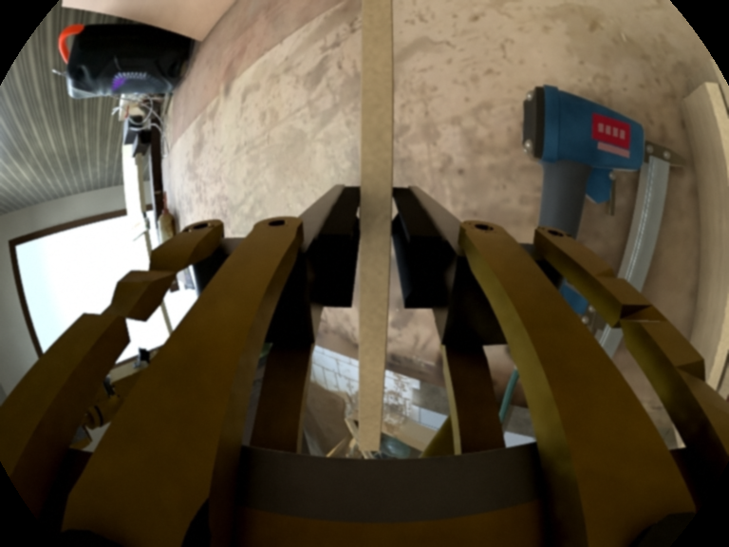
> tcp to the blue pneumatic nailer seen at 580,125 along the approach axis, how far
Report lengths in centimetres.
4.0 cm
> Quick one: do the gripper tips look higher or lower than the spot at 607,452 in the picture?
higher
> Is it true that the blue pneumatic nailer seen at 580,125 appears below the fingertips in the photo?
no
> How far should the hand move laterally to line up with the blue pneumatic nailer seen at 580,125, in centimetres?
right 13.8 cm
